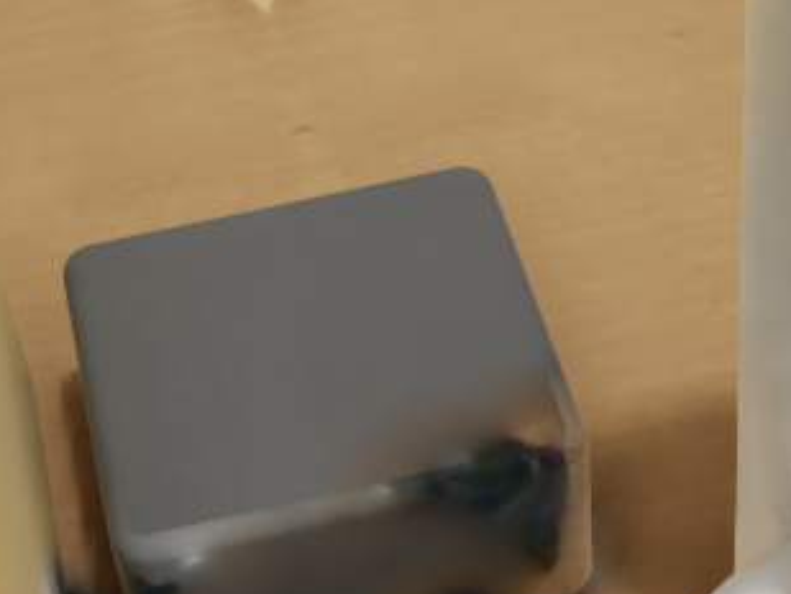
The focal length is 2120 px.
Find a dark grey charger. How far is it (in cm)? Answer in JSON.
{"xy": [323, 380], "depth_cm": 30.2}
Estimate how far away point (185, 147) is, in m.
0.39
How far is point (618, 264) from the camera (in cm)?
36.3
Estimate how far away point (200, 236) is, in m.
0.32
